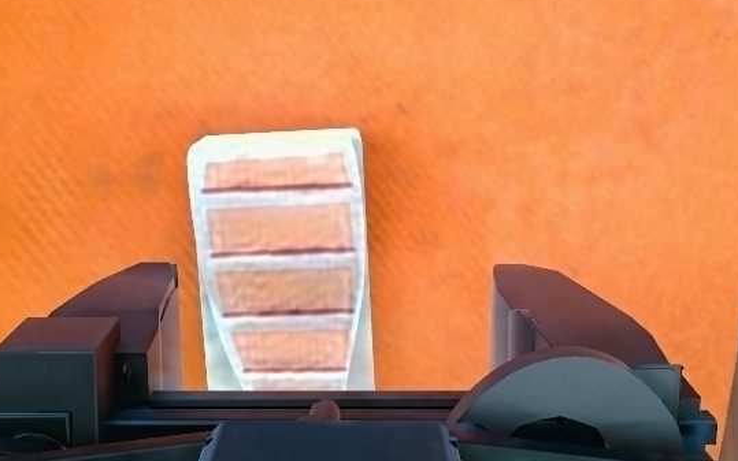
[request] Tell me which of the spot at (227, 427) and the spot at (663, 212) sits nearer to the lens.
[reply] the spot at (227, 427)
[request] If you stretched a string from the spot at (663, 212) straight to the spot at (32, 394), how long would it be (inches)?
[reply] ~6.0 in
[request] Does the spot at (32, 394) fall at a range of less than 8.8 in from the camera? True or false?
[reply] true
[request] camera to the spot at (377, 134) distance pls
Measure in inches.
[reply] ~8.4 in
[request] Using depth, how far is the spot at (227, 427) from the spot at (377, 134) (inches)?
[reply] ~4.7 in
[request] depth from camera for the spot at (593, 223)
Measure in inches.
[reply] ~8.6 in
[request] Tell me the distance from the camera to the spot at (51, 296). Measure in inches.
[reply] ~8.6 in
